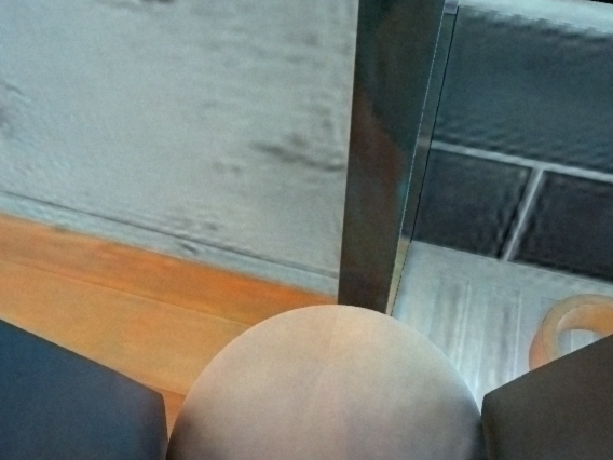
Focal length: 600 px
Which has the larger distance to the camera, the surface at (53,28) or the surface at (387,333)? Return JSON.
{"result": "surface at (53,28)"}
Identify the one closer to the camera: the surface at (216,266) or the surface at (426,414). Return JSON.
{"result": "surface at (426,414)"}
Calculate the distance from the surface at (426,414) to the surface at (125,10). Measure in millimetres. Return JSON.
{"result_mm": 126}
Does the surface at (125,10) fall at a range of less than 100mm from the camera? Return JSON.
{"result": false}
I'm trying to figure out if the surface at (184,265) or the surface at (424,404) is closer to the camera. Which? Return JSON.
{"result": "surface at (424,404)"}
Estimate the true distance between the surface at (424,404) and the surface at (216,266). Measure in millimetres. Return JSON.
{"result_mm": 164}
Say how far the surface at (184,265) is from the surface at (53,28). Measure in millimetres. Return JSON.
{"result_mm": 94}
